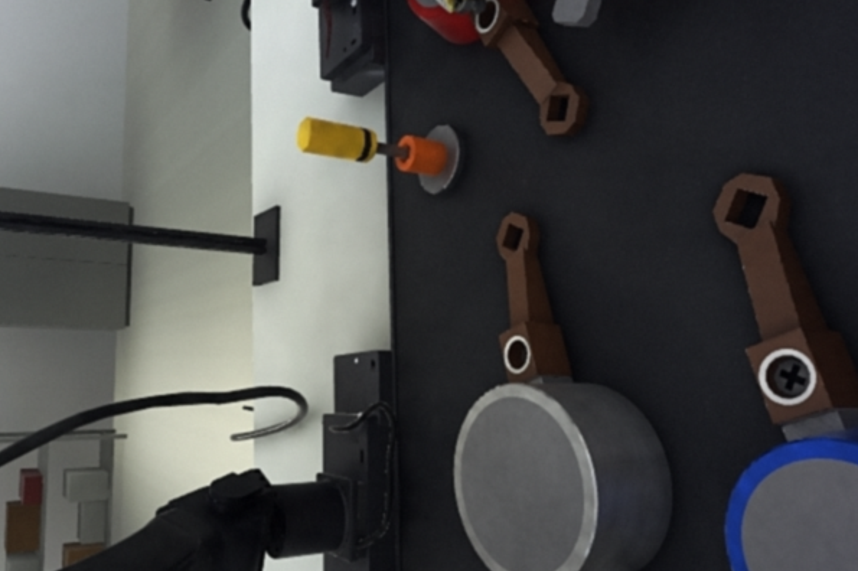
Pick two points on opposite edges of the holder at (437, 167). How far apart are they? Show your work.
Real span ~ 5.1 cm
Edge pixels: (404, 171), (465, 151)
Span in pixels = sqrt((465 - 404)**2 + (171 - 151)**2) = 64 px
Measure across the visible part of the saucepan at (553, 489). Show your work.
Real span ~ 12.9 cm
Edge pixels: (454, 454), (667, 529)
Span in pixels = sqrt((667 - 454)**2 + (529 - 454)**2) = 226 px
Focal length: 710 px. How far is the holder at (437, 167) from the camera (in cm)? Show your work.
Depth = focal length * real span / span in pixels = 710 * 5.1 / 64 = 56.6 cm
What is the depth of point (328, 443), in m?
0.68
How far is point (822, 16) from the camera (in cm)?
33.1
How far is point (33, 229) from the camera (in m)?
0.82
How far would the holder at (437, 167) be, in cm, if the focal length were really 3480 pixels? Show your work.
Depth = focal length * real span / span in pixels = 3480 * 5.1 / 64 = 277.3 cm
